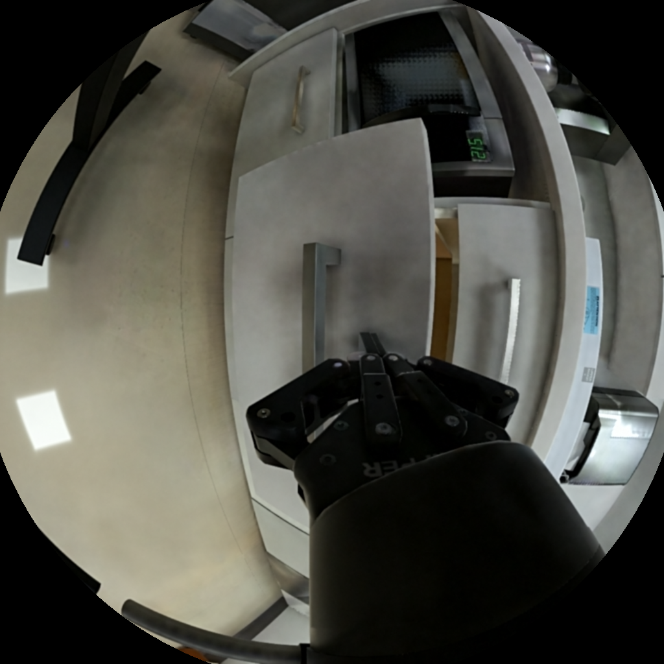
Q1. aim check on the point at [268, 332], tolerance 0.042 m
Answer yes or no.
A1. No

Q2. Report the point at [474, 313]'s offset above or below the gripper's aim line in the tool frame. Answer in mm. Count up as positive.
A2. -17

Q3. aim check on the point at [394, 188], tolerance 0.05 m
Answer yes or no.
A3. No

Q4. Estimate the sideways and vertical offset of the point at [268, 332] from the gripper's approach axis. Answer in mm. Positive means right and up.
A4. -86, -15

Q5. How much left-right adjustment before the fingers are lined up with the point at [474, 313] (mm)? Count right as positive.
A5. +185

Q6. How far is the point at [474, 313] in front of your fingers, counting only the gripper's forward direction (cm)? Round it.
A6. 13

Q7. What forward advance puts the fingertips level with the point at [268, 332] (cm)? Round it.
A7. 6

